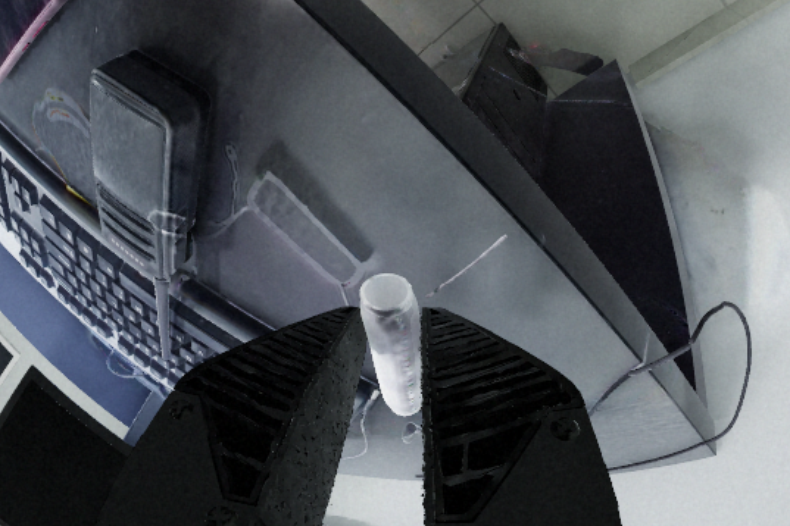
What lateral and vertical jog brings the TCP onto the line toward the phone at x=33, y=2?
(a) 0.178 m right / 0.125 m up
(b) 0.178 m left / 0.125 m down
(c) 0.178 m right / 0.125 m down
(d) 0.178 m left / 0.125 m up
d
How far must the end effector move forward until its tips are level with the phone at x=33, y=2?
(a) 0.039 m
(b) 0.082 m
a
